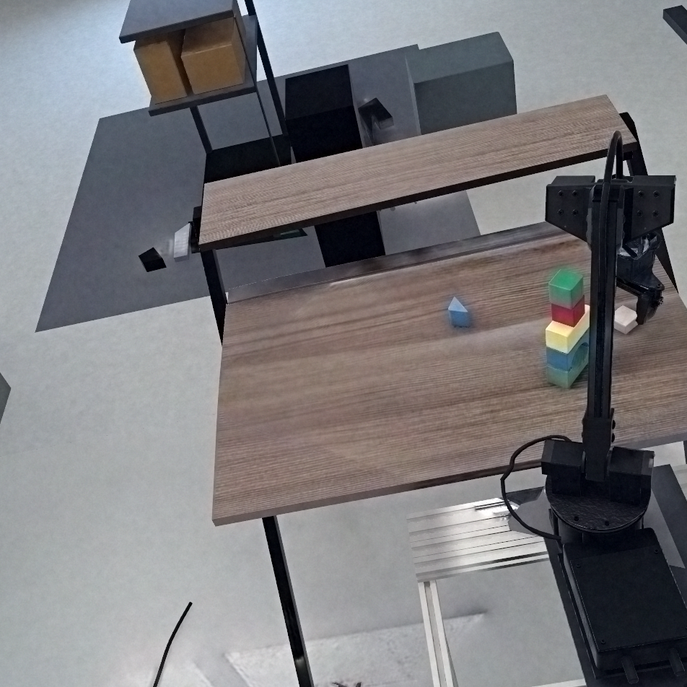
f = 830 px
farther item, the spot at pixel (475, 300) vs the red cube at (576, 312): the spot at pixel (475, 300)
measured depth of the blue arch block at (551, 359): 102.7 centimeters
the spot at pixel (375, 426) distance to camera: 106.2 centimeters
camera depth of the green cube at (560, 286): 95.8 centimeters
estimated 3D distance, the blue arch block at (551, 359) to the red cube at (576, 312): 7.6 centimeters
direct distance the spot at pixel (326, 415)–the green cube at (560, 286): 34.2 centimeters
